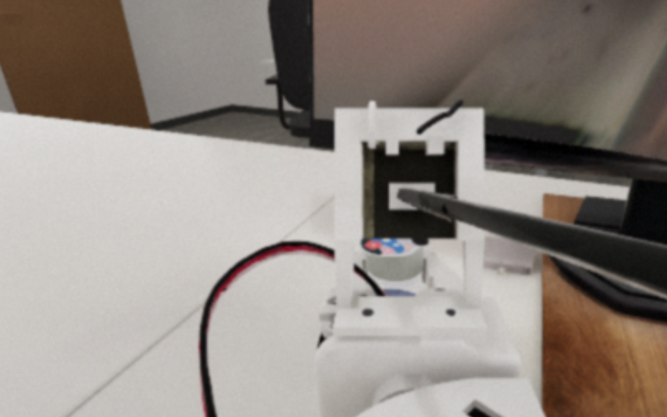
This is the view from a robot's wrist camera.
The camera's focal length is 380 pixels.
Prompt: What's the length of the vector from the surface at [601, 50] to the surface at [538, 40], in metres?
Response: About 0.049 metres

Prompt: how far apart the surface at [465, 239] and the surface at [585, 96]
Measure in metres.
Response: About 0.257 metres

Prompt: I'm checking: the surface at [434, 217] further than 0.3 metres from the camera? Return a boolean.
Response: False

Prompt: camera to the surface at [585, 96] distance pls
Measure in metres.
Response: About 0.276 metres

